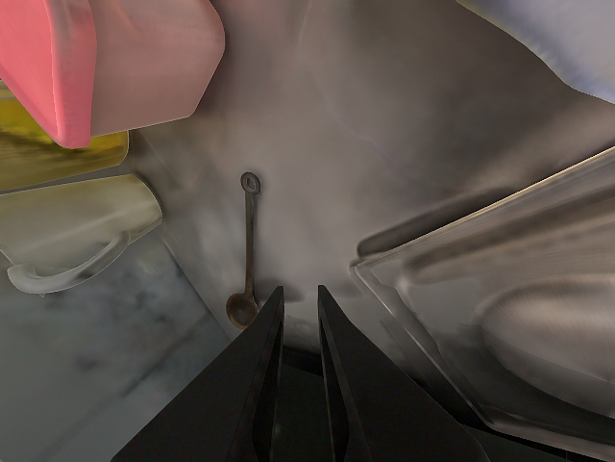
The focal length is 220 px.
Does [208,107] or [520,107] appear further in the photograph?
[208,107]

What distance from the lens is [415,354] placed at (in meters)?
0.175

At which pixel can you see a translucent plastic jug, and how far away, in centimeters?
(55, 222), 20.6 centimeters

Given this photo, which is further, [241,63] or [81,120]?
[241,63]

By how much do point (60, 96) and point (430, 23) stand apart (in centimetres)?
15.3

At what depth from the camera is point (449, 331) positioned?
0.139 meters

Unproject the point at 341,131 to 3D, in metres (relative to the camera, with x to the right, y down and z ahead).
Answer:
(0.019, -0.055, 0.121)

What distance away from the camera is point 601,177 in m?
0.066

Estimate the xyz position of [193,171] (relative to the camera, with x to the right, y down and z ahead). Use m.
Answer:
(-0.111, -0.057, 0.211)

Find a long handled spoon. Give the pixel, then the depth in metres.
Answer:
(240, 303), 0.283 metres

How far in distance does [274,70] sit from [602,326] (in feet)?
0.612

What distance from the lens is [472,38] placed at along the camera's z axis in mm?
80

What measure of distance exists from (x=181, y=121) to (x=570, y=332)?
0.892 feet

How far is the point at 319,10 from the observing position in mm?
100

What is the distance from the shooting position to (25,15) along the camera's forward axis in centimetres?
8.2

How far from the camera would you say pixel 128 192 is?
0.257 m

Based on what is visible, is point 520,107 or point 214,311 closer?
point 520,107

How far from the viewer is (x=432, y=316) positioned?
14.0cm

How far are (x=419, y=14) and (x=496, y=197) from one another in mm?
82
